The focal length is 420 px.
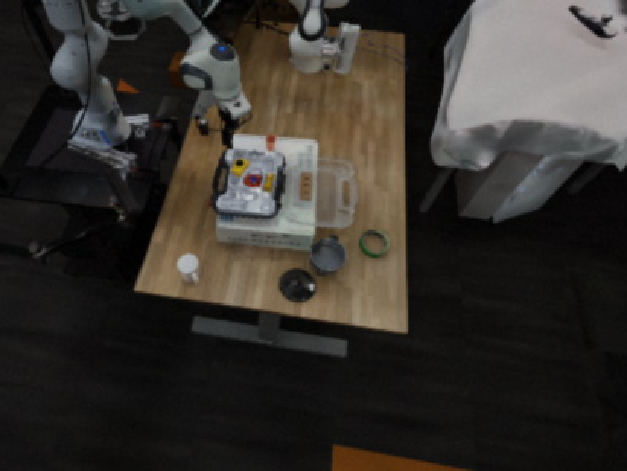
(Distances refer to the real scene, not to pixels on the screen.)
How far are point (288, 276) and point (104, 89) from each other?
0.872 metres

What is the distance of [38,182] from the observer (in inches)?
55.77

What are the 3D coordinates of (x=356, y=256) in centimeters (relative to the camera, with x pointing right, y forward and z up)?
(14.8, 151.0, -7.7)

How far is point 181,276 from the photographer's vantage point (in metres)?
1.368

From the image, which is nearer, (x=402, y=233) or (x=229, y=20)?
(x=402, y=233)

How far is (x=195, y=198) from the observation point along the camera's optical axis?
5.101 feet

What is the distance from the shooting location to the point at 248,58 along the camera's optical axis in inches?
78.54

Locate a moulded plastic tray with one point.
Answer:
[253, 200]

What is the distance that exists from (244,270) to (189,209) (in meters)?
0.331

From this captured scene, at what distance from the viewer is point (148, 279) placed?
136.6cm

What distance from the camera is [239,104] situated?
1221mm

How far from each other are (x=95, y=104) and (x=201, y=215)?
1.724 feet

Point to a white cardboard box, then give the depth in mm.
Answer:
[274, 237], 1421 mm

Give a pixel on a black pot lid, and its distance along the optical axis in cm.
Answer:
(299, 279), 140.8 cm

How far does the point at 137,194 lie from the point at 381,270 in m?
0.909

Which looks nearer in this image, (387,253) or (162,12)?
(162,12)

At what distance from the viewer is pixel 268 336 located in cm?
192.7

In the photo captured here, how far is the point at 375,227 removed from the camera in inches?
62.24

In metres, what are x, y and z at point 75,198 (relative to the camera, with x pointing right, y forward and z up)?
(-0.860, 1.401, 0.132)

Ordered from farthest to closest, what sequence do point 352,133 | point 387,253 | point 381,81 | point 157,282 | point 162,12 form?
point 381,81 → point 352,133 → point 387,253 → point 157,282 → point 162,12
